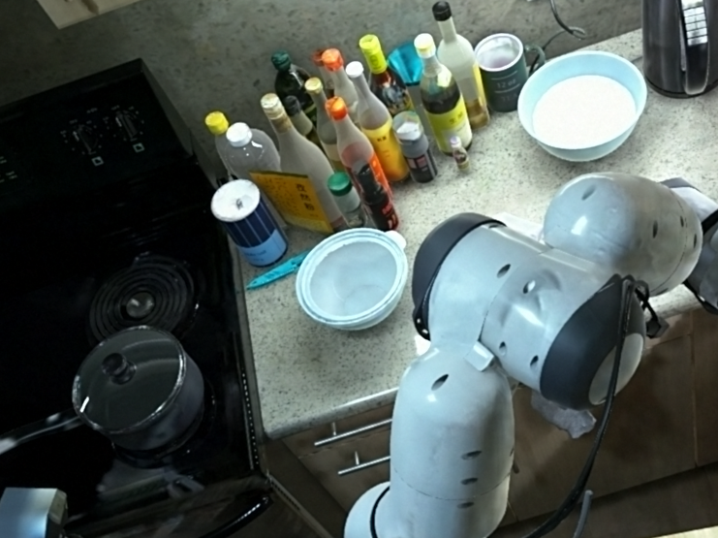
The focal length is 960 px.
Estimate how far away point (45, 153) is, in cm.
160.8
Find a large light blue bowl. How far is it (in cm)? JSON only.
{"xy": [567, 64], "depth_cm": 170.6}
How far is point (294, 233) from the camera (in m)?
1.768
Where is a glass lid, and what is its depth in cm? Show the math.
Pixel: (107, 377)
Endpoints: (85, 423), (173, 335)
Size in the image = √((173 − 85)² + (423 − 335)²) = 124 px
Real size ≈ 18.9 cm
Distance from the camera = focal length × real size ÷ size in the image = 960 × 18.9 ÷ 124 = 146.3 cm
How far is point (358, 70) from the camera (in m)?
1.549
